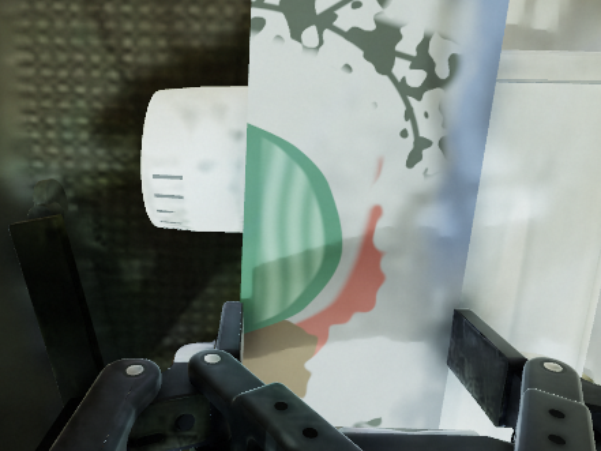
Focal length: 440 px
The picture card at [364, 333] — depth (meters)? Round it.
~0.16 m.
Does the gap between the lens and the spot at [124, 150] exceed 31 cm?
Yep.
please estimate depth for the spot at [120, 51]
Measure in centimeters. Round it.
~69 cm.
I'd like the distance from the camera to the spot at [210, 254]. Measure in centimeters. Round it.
~79 cm.
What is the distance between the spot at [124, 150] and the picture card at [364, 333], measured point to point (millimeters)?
~674 mm.
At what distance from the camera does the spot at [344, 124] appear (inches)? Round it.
~6 in.
